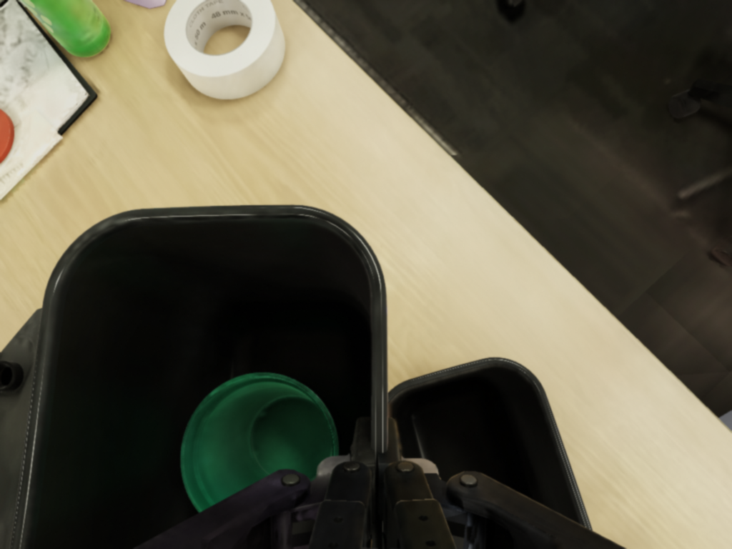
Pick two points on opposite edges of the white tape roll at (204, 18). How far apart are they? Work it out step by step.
Actual size ≈ 13.6 cm
Edge pixels: (167, 49), (285, 49)
Size in the image = 285 − 167 = 118 px
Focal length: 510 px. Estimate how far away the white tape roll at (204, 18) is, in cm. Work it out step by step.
Distance = focal length × actual size / size in the image = 510 × 13.6 / 118 = 58.8 cm
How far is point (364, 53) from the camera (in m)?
1.483
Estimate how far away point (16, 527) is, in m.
0.171
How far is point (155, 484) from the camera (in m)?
0.259
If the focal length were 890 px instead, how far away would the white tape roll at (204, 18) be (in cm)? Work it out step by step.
Distance = focal length × actual size / size in the image = 890 × 13.6 / 118 = 102.6 cm
